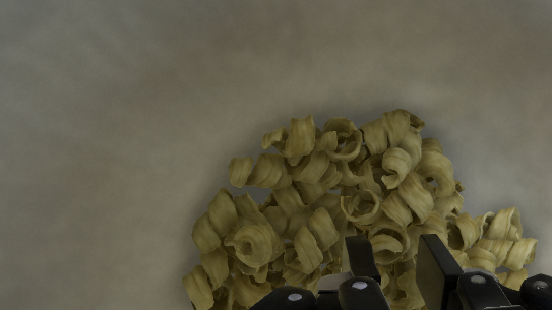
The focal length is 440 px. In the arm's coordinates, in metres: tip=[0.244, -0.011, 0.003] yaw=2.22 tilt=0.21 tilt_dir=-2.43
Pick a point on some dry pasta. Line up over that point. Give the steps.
Dry pasta: pixel (311, 247)
Spot straight below the gripper: (381, 244)
Error right in the picture ≈ -0.031 m
Error up in the picture ≈ -0.001 m
Picture right, in the arm's axes = (cos(yaw), sin(yaw)) = (cos(2.22), sin(2.22)) = (-0.605, 0.797)
Picture up, in the arm's axes = (-sin(yaw), cos(yaw)) = (-0.797, -0.605)
Move = error right * picture right + error up * picture up = -0.031 * (-0.605, 0.797) + (-0.001) * (-0.797, -0.605) = (0.020, -0.024) m
Goal = tip + move = (0.244, -0.011) + (0.020, -0.024) = (0.264, -0.035) m
Distance to move = sqrt(0.020^2 + (-0.024)^2) = 0.031 m
Already lined up (within 0.02 m)? 0.031 >= 0.02, so no
